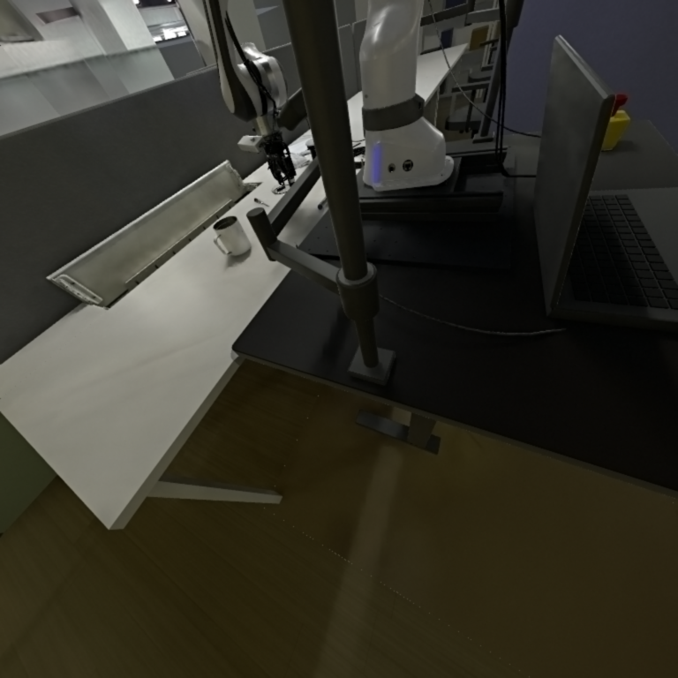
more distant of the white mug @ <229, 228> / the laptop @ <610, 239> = white mug
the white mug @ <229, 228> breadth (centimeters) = 10.4
